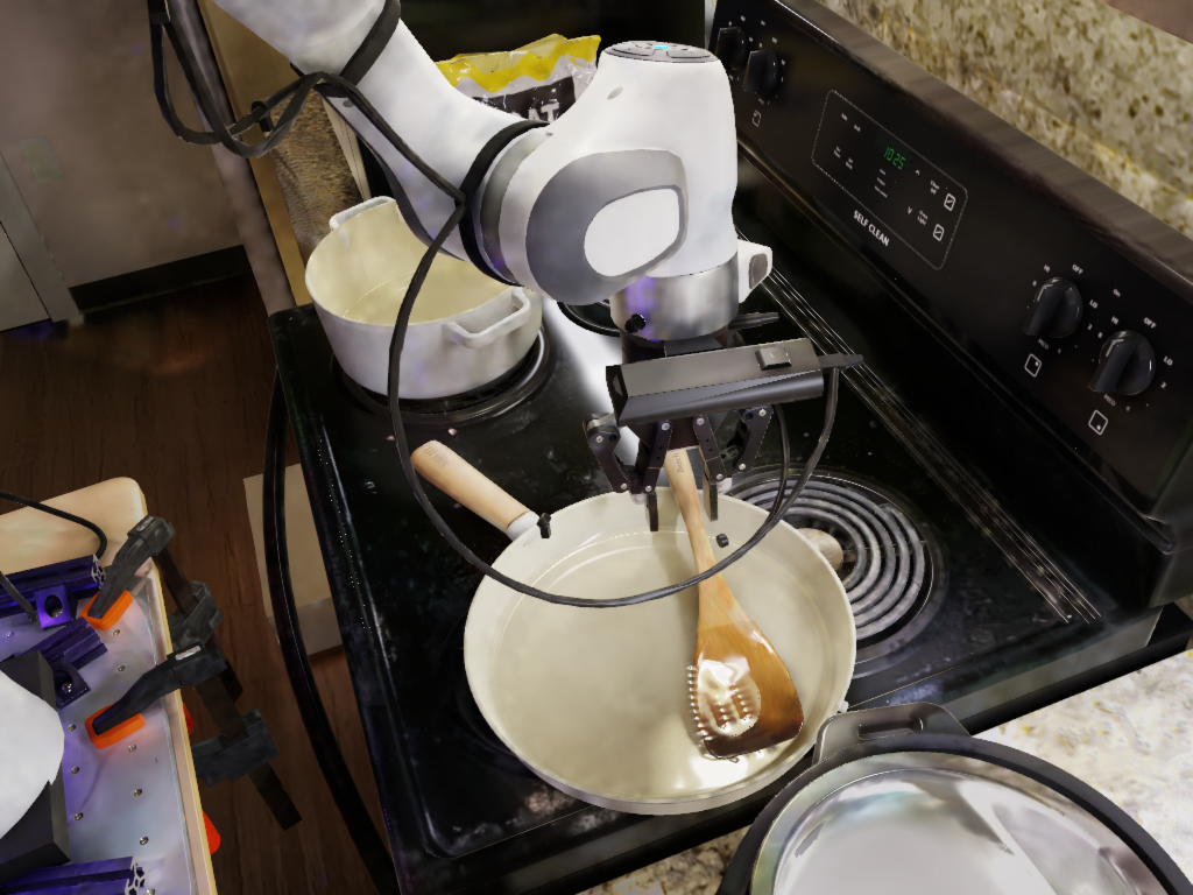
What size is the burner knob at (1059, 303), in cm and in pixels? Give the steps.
Real size ≈ 4.3 cm
Edges: (1047, 335), (1068, 281)
Size in pixels = √((1068 − 1047)² + (335 − 281)²) = 58 px
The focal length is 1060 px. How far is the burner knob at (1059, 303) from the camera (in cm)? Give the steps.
Distance = focal length × real size / size in pixels = 1060 × 4.3 / 58 = 78.6 cm
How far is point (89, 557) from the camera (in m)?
0.887
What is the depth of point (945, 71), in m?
1.002
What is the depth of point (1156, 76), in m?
0.771
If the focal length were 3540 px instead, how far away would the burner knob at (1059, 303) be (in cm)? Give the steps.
Distance = focal length × real size / size in pixels = 3540 × 4.3 / 58 = 262.4 cm
